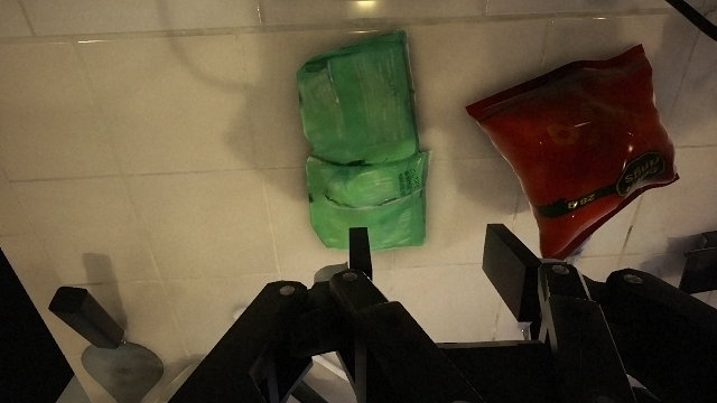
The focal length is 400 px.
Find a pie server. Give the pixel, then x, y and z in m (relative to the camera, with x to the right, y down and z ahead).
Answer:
(111, 364), at (-0.268, 0.177, 0.435)

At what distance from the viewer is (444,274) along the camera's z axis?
393mm

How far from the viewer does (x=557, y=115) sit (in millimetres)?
264

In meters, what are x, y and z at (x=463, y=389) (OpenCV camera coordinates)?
(0.019, 0.035, 0.074)

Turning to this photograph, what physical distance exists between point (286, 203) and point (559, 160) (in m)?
0.214

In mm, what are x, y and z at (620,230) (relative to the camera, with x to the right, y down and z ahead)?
(245, 27, 375)

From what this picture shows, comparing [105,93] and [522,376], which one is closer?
[522,376]

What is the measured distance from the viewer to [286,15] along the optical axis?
0.901 ft

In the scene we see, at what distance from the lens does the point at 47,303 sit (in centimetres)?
39.1

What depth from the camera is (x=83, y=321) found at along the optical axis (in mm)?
323

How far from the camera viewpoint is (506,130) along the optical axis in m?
0.279

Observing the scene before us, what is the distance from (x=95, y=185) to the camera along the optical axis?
332mm

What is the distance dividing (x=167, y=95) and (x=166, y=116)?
0.017 m

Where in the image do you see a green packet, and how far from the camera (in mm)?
[385,189], 322 mm

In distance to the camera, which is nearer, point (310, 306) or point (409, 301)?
point (310, 306)

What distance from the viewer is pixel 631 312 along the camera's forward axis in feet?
0.372

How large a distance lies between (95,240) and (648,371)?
40.1 cm

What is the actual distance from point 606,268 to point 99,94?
47.2cm

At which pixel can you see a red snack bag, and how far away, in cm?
(562, 122), 26.2 cm

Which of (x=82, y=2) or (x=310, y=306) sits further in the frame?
(x=82, y=2)
